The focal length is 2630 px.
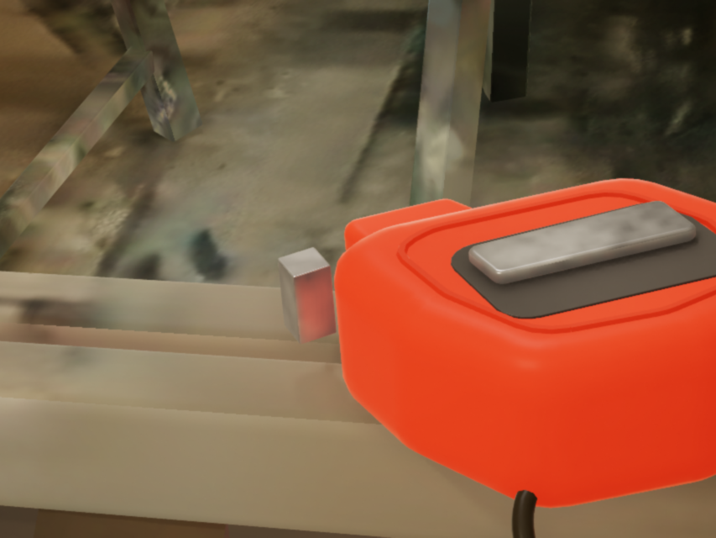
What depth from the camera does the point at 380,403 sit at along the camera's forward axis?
45.0 cm

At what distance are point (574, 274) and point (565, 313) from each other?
0.012 metres

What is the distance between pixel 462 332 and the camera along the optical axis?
1.402 ft

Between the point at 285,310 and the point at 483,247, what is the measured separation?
0.153 feet

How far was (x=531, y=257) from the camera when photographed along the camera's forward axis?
17.27 inches

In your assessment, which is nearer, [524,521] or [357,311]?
[524,521]

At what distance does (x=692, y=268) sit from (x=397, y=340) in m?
0.050

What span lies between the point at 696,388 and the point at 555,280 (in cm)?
3.1

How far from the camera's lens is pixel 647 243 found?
17.38 inches

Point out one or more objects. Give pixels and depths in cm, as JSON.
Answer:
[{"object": "red tape measure", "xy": [521, 353], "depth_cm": 42.0}]

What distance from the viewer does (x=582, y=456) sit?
0.425 meters

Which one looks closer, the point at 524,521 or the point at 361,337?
the point at 524,521

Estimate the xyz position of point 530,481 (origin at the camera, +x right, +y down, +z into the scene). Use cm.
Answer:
(2.8, 3.4, 42.8)

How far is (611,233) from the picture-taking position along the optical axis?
17.48 inches

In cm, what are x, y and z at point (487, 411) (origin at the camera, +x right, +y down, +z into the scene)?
(2.1, 2.3, 42.7)

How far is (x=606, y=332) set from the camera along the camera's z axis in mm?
422

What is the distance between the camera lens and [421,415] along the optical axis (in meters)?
0.440
